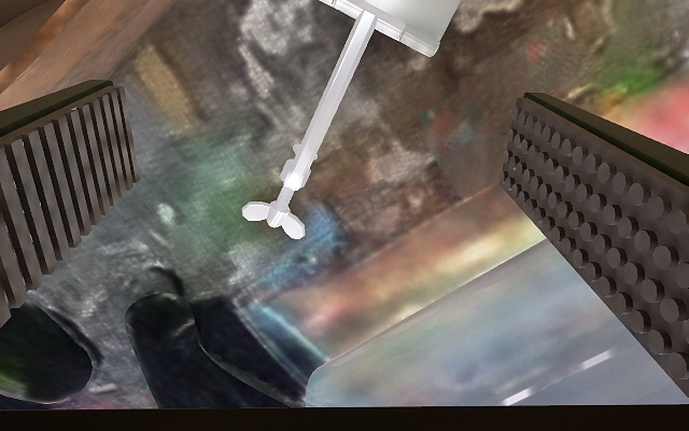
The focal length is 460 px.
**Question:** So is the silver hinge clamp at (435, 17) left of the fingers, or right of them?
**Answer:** right

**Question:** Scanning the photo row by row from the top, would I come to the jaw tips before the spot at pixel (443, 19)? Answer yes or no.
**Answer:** no

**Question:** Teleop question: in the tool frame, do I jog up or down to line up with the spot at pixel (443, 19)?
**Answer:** up

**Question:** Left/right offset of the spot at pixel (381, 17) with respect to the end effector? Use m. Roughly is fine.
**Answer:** 0.02 meters right

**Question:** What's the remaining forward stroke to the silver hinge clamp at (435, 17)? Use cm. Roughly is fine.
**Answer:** about 6 centimeters

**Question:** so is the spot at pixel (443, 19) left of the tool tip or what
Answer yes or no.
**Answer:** no

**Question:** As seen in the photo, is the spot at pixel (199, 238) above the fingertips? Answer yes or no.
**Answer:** no

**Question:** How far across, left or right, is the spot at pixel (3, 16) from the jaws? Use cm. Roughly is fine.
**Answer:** 12 centimeters left

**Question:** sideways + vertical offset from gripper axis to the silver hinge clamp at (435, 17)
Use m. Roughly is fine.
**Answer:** 0.04 meters right, 0.02 meters up

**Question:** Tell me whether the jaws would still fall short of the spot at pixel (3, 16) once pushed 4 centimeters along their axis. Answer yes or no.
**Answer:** yes

